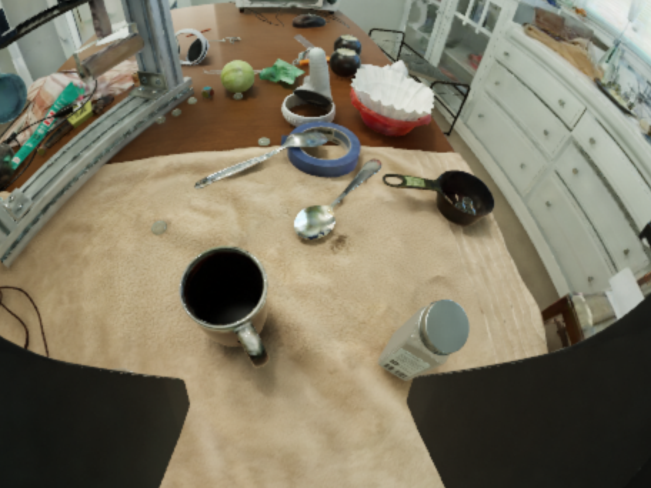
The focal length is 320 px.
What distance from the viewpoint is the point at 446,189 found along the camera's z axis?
45.6 centimetres

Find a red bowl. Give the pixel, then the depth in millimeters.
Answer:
[374, 117], 492 millimeters

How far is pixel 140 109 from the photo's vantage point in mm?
450

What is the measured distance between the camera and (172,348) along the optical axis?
0.285m

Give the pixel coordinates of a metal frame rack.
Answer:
(53, 177)

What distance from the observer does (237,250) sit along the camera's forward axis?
0.261 m

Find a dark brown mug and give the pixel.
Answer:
(226,303)

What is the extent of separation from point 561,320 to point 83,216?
1.493 meters

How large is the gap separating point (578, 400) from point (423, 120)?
524 millimetres

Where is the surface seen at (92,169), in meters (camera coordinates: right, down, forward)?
(-0.365, -0.128, 0.399)

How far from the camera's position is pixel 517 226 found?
1.578 meters

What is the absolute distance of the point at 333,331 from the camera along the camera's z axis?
0.321 metres

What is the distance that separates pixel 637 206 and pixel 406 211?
48.04 inches

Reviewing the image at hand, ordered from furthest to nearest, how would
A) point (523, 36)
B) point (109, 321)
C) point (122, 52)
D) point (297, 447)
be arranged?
point (523, 36), point (122, 52), point (109, 321), point (297, 447)

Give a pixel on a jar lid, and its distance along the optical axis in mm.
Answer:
[451, 330], 225 mm

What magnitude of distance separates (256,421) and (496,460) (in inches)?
10.44

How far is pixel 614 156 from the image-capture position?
899 mm

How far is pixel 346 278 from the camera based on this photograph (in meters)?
0.354

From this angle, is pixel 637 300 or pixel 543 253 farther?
pixel 543 253

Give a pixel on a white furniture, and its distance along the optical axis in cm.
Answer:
(534, 72), 122.2 cm

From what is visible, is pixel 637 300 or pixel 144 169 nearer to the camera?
pixel 144 169

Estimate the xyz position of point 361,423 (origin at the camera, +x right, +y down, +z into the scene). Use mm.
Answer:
(40, 172, 273)
